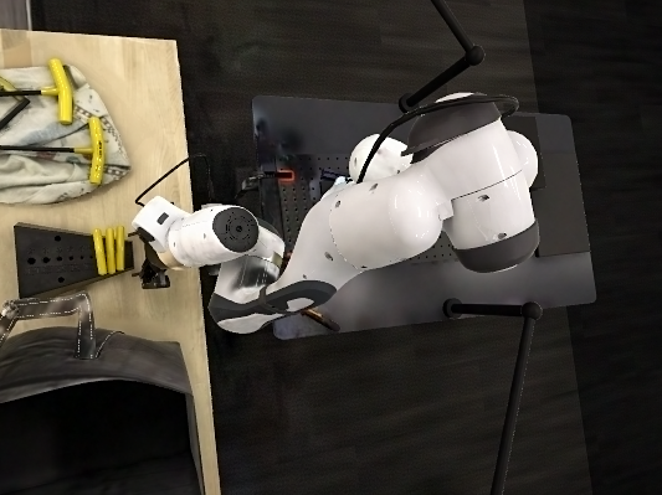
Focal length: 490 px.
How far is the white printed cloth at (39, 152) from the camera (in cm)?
89.4
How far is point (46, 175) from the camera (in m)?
0.913
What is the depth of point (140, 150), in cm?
99.0
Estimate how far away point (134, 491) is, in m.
0.792
